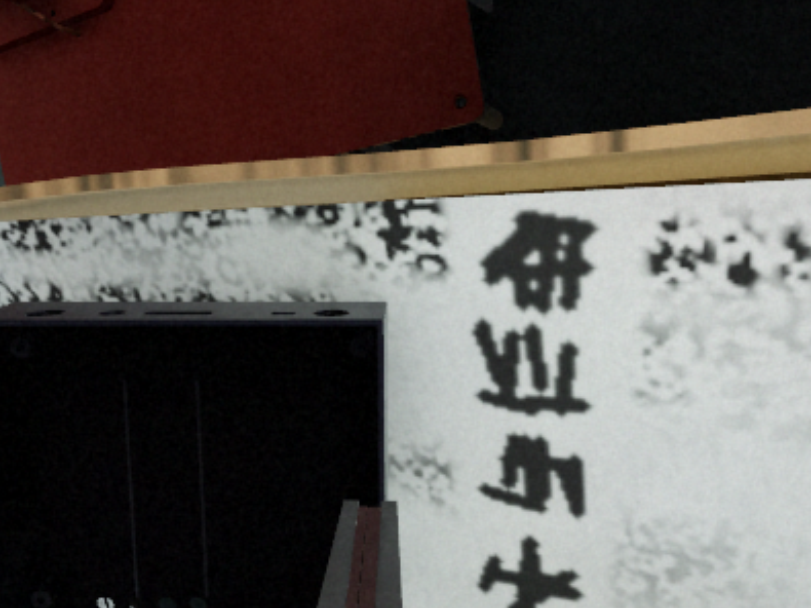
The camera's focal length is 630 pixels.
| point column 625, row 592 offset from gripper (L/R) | Right by 3.0 inches |
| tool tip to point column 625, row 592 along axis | 1.6 inches |
